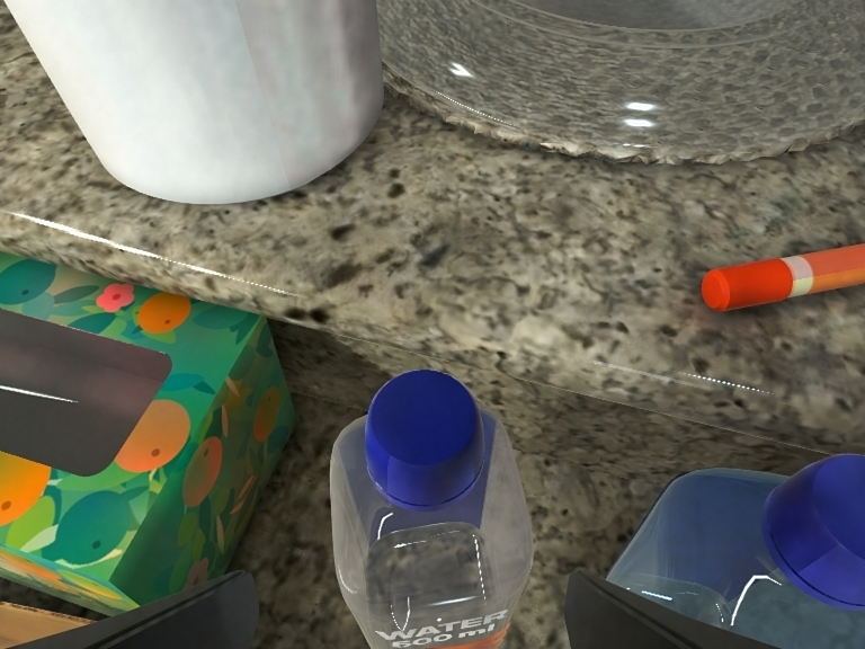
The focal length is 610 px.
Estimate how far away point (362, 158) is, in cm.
29.5
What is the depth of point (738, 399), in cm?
22.5
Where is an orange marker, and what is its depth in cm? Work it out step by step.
Location: (849, 264)
Edge pixels: (822, 251), (829, 289)
Apparent size = sqrt((829 - 822)^2 + (289 - 251)^2) = 39 px
Real size ≈ 1.5 cm
Distance from the camera = focal length * real size / apparent size = 610 * 1.5 / 39 = 23.5 cm
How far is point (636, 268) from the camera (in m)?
0.254
